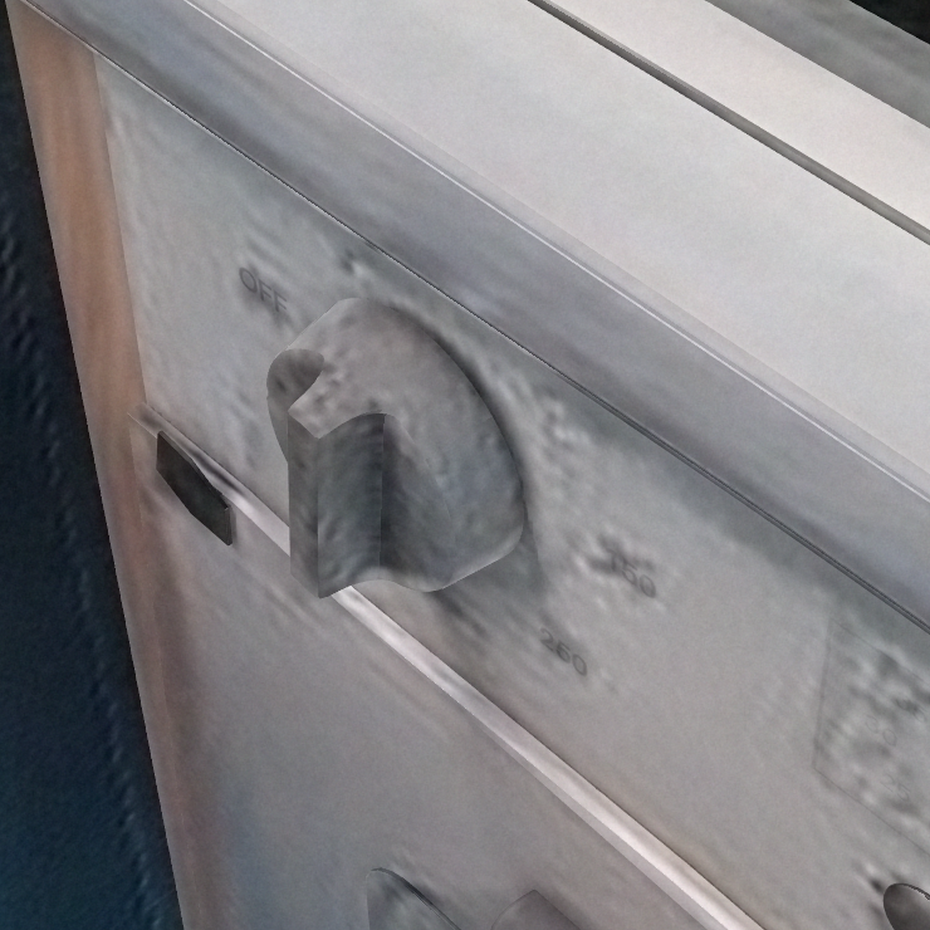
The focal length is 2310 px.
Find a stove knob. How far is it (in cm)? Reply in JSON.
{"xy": [421, 481], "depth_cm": 31.0}
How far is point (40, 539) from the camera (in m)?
0.652
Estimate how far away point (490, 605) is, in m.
0.341
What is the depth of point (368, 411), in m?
0.306
